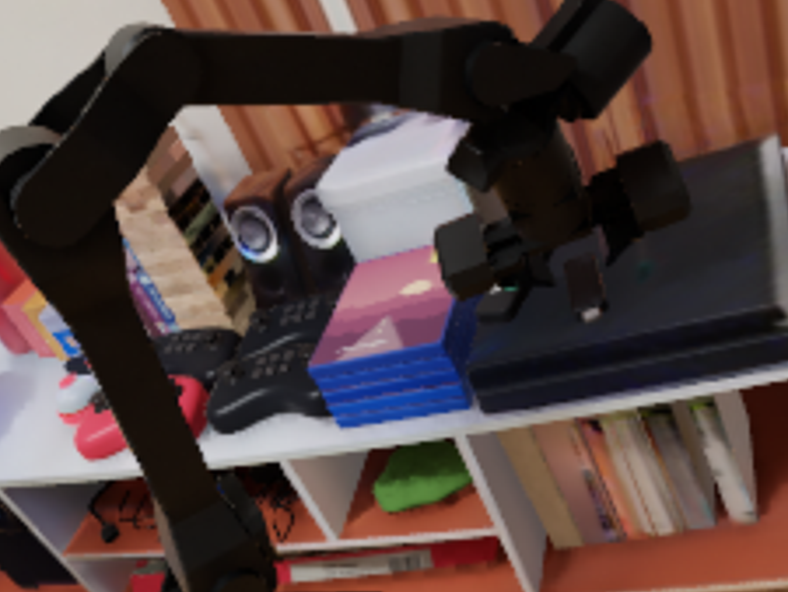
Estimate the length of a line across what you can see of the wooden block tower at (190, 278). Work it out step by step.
Physical size ≈ 9.7 cm
Edges: (161, 293), (237, 255)
Apparent size = √((237 − 161)² + (293 − 255)²) = 85 px
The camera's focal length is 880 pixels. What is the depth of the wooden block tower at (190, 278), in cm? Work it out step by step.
Distance = focal length × physical size ÷ apparent size = 880 × 9.7 ÷ 85 = 100.4 cm
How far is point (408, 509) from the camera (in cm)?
89.5
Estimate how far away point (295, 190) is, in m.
0.952
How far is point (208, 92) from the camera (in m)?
0.444
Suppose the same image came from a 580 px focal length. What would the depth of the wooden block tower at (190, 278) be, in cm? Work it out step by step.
Distance = focal length × physical size ÷ apparent size = 580 × 9.7 ÷ 85 = 66.2 cm
